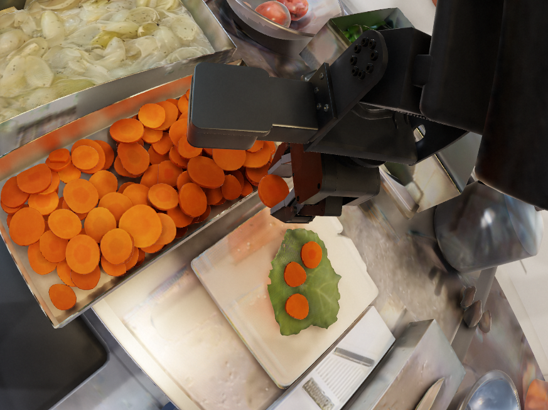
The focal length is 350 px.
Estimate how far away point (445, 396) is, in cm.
42.4
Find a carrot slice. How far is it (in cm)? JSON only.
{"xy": [80, 199], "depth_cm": 30.7}
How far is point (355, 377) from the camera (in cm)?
40.8
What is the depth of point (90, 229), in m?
0.305
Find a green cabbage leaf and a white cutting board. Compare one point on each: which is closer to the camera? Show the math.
Green cabbage leaf: pixel (319, 289), depth ≈ 42.7 cm
White cutting board: pixel (250, 310), depth ≈ 37.3 cm
Comparison: 37.3 < 42.7
Closer: white cutting board
